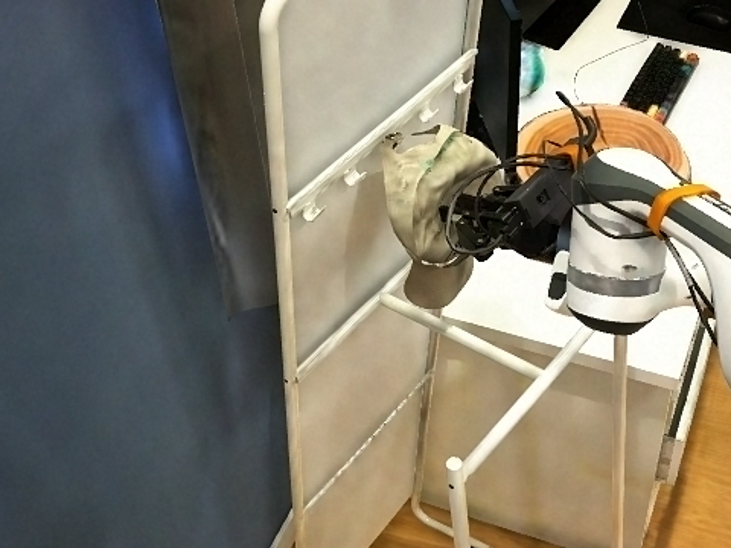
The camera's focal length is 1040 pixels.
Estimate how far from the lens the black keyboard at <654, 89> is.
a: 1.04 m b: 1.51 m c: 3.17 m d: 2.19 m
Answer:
d
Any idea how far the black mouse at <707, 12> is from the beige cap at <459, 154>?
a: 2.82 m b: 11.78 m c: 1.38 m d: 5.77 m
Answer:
c
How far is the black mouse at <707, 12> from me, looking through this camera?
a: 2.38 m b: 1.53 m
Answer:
a
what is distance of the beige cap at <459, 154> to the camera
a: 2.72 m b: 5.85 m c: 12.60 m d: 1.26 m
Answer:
d
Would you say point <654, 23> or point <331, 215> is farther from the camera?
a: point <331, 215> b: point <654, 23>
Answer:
b
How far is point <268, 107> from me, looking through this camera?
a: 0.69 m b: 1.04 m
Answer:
b
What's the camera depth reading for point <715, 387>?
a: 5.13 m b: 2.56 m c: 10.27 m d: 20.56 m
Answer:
b
